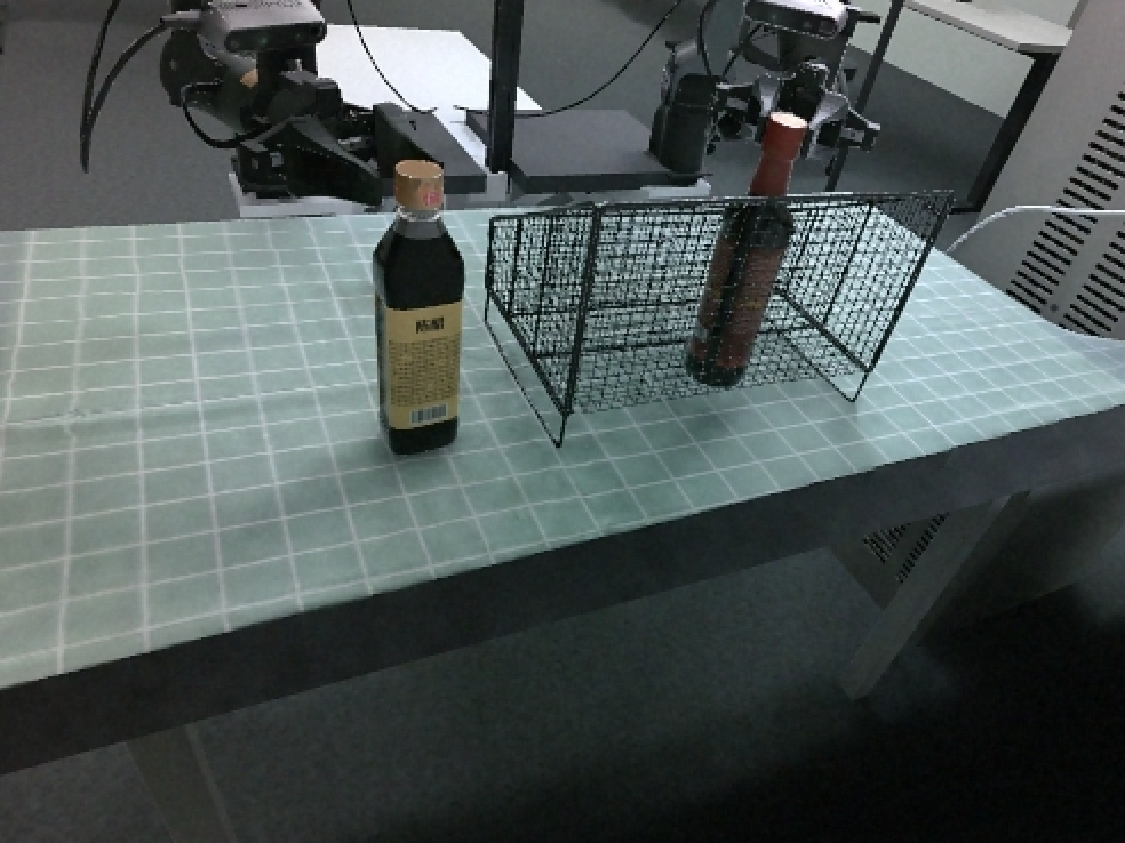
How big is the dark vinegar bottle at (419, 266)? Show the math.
Real span ≈ 24.0 cm
Edges: (419, 159), (419, 451)
Span in pixels = 451 - 159 = 292 px
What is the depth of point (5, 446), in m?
0.603
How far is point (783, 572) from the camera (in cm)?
167.2
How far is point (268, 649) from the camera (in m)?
0.544
